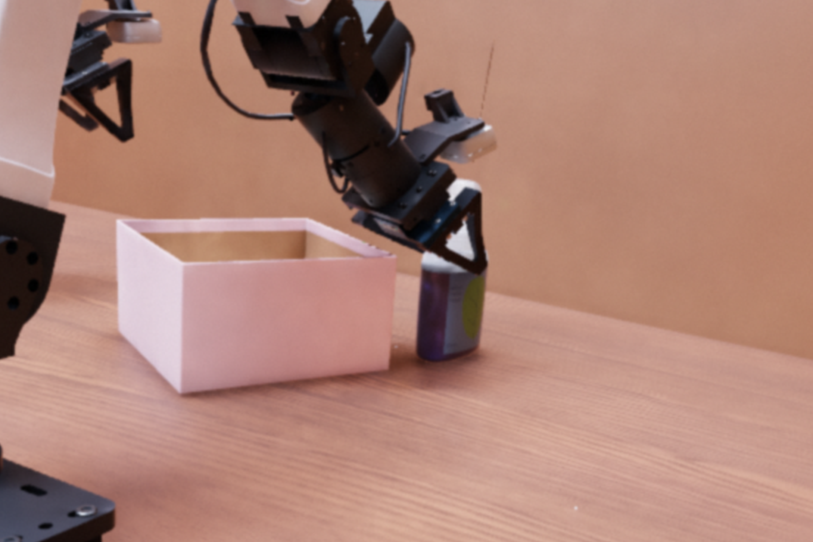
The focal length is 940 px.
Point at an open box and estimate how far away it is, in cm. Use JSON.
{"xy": [292, 279], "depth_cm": 75.4}
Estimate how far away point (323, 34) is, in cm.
66.6
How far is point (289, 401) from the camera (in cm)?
73.7
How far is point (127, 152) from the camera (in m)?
1.42
